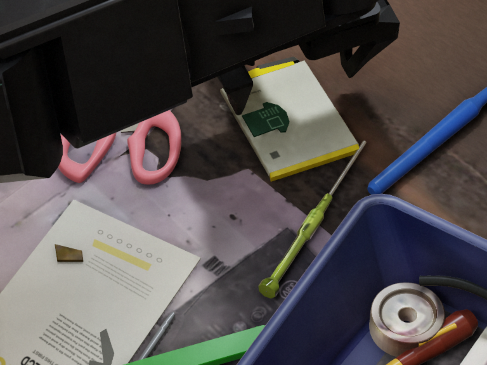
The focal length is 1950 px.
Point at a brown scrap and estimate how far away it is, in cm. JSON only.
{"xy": [61, 255], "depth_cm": 135.8}
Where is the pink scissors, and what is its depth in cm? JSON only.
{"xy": [172, 122], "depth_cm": 142.9}
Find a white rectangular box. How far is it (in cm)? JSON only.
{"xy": [279, 133], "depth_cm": 142.9}
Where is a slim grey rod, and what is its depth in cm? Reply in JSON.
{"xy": [143, 355], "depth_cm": 130.7}
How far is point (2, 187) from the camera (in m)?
1.402
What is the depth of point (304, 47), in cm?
135.3
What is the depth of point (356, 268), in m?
1.307
